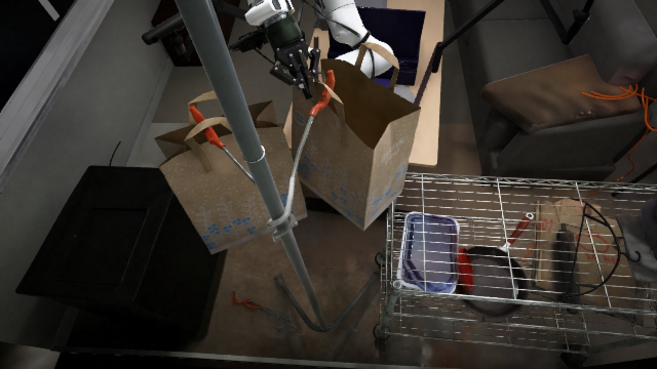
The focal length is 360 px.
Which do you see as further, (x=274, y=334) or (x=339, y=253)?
(x=339, y=253)

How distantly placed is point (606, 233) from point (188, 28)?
5.215 ft

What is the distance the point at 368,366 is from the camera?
1.740 metres

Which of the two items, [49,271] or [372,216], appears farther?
[49,271]

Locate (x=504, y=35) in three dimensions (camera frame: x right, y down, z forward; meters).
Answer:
(1.101, -0.934, 2.282)

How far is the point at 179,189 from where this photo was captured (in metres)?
0.873

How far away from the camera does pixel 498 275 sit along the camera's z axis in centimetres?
132.2

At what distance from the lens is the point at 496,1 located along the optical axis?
1324 mm

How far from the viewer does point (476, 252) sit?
4.454 ft

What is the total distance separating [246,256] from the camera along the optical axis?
214.3 centimetres

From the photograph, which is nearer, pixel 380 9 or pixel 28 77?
pixel 380 9

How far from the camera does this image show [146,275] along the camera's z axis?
1.408m

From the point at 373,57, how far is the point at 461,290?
2.880ft

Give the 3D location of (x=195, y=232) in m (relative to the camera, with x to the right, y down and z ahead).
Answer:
(-0.668, 0.240, 1.833)

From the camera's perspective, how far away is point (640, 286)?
1264mm

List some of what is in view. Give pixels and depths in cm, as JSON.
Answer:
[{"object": "grey metal stand", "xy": [229, 84], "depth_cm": 37.0}]

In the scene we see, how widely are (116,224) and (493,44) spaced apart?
228.0cm

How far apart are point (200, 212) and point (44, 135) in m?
1.423
